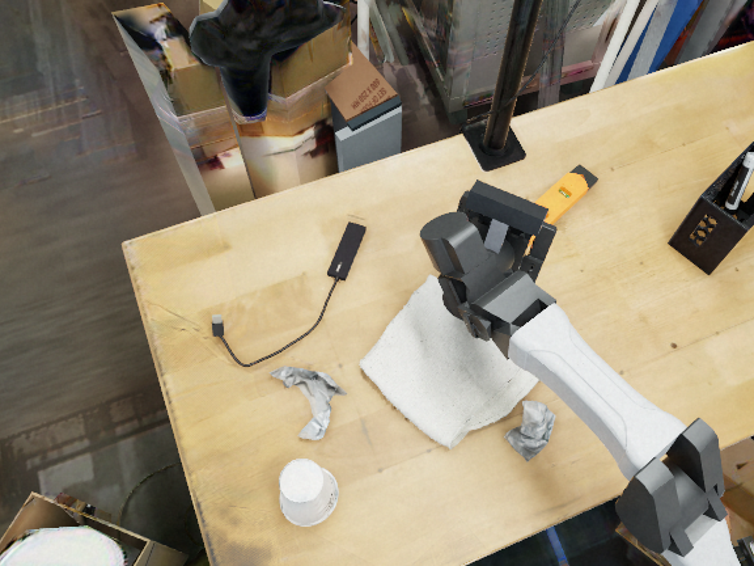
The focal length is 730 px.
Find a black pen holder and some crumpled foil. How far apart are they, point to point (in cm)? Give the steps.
Black pen holder: pixel (729, 231), depth ≈ 99.3 cm
Crumpled foil: pixel (537, 413), depth ≈ 96.8 cm
Difference in the image plane ≈ 36.0 cm
Depth difference = 99.3 - 96.8 = 2.5 cm
Straight-line distance = √(difference in the image plane² + depth difference²) = √(36.0² + 2.5²) = 36.1 cm
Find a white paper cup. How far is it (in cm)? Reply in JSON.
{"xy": [313, 501], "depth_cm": 83.9}
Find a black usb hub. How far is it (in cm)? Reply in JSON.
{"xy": [355, 233], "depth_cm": 108.6}
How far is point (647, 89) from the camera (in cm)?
124.5
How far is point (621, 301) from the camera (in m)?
1.065
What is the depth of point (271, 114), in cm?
152.1
